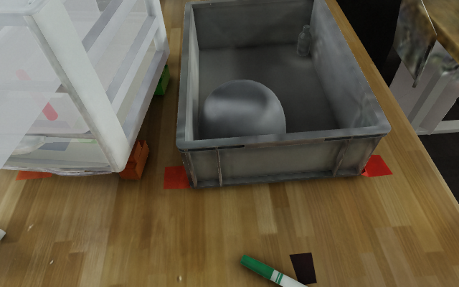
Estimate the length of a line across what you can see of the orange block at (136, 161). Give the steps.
Actual span ≈ 6.9 cm
Edges: (127, 179), (146, 143)
Span in the image = sqrt((146 - 127)^2 + (179 - 143)^2) = 41 px
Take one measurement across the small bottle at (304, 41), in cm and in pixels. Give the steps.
Actual span ≈ 6.9 cm
Edges: (302, 55), (307, 25)
Span in the image = sqrt((307 - 302)^2 + (55 - 25)^2) = 30 px
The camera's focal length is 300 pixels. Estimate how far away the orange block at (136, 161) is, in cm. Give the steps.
Distance from the camera = focal length * actual span / span in the image = 300 * 6.9 / 41 = 50.5 cm
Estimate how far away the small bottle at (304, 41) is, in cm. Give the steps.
Distance from the camera = focal length * actual span / span in the image = 300 * 6.9 / 30 = 69.0 cm
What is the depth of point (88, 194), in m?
0.497
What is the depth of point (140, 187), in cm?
50.1
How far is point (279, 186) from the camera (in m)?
0.492
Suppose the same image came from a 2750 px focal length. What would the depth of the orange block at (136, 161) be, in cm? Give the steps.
Distance from the camera = focal length * actual span / span in the image = 2750 * 6.9 / 41 = 462.8 cm
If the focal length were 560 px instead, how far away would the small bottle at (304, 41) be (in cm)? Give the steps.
Distance from the camera = focal length * actual span / span in the image = 560 * 6.9 / 30 = 128.8 cm
